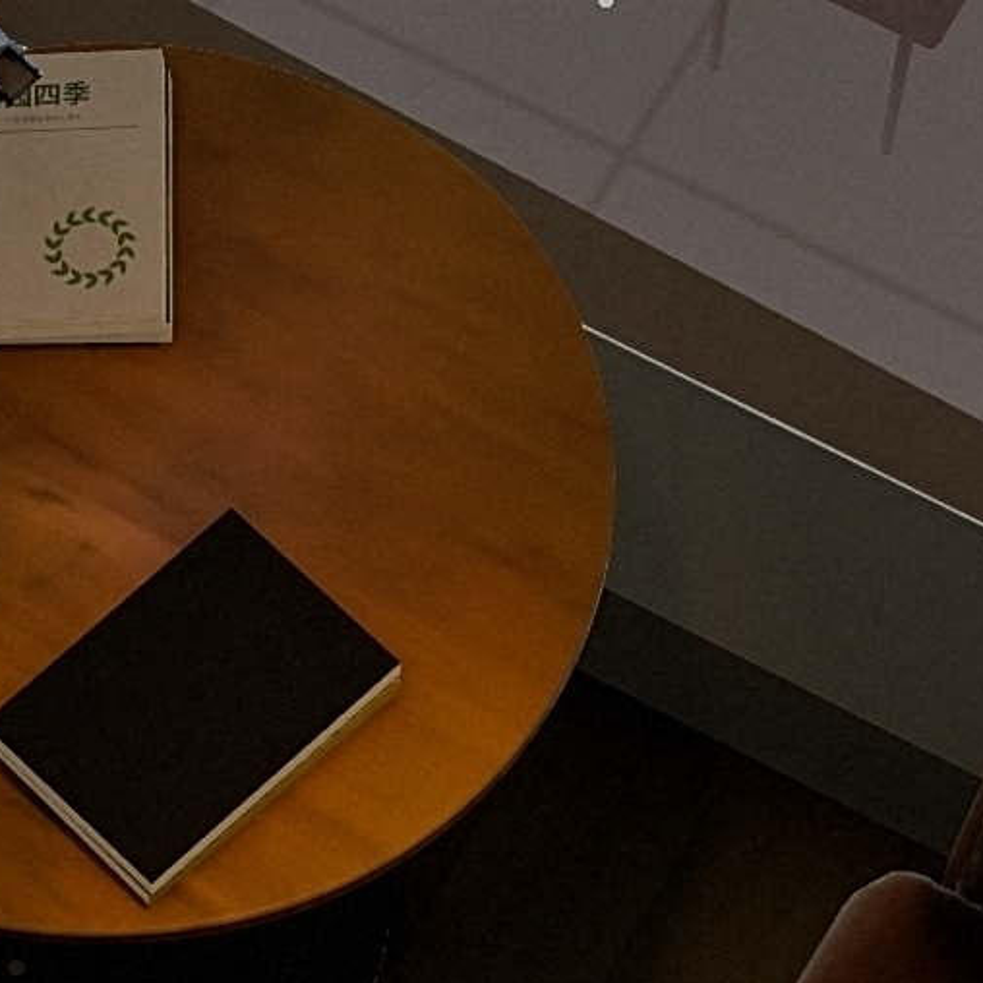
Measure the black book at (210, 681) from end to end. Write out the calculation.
Actual size ≈ 23.9 cm
Edges: (63, 812), (318, 586)
Apparent size = √((318 − 63)² + (812 − 586)²) = 341 px
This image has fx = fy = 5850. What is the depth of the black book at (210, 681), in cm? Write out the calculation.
Depth = focal length × actual size ÷ apparent size = 5850 × 23.9 ÷ 341 = 410.0 cm
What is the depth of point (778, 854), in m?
4.753
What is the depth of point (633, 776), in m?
4.782
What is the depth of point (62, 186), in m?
4.089
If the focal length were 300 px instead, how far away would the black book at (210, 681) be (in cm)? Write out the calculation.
Depth = focal length × actual size ÷ apparent size = 300 × 23.9 ÷ 341 = 21.0 cm
